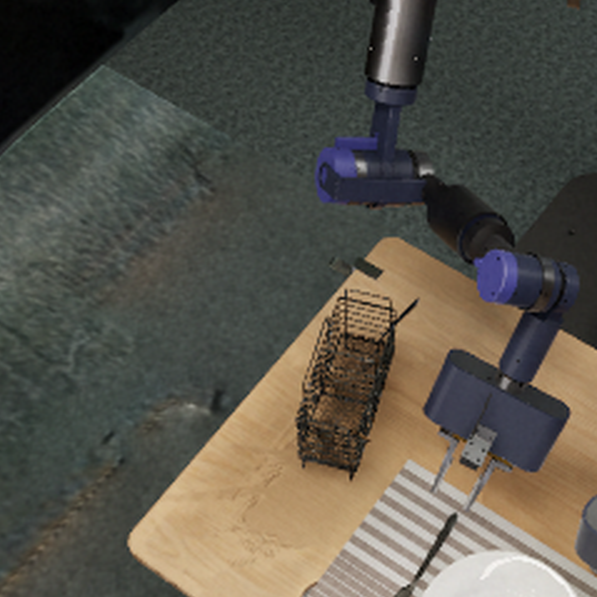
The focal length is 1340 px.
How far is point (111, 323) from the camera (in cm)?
261.0
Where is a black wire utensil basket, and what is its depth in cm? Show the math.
Pixel: (303, 410)
Edge pixels: (307, 371), (381, 394)
Size in the image = √((381 - 307)² + (394 - 371)²) = 77 px
Actual size ≈ 10.6 cm
Distance = focal length · actual size / size in the image = 1340 · 10.6 / 77 = 184.5 cm
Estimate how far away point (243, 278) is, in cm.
268.5
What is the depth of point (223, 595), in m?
1.65
